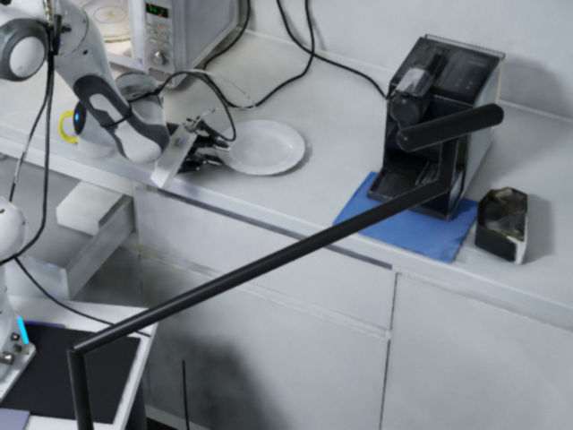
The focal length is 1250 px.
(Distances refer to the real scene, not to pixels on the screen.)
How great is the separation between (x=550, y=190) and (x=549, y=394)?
1.379 feet

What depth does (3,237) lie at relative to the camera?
2.107 metres

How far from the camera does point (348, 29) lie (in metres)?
2.890

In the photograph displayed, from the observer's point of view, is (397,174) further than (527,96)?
No

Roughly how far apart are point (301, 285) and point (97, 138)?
1.753 feet

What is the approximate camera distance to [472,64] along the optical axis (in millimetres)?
2508

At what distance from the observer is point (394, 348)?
2.604m

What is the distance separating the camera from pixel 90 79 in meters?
2.182

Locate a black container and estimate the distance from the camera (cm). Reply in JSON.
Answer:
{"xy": [491, 226], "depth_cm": 243.3}

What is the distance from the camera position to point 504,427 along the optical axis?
2599 millimetres

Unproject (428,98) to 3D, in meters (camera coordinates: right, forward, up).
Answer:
(0.275, 2.428, 0.226)

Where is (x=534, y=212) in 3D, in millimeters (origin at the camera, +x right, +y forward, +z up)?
(500, 2531, 5)

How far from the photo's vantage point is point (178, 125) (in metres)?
2.520

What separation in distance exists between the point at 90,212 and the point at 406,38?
2.654 ft

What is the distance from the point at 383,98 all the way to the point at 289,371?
64.6 centimetres

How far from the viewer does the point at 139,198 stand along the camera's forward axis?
2.674 metres

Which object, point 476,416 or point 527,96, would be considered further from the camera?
point 527,96

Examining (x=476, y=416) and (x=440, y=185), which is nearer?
(x=440, y=185)
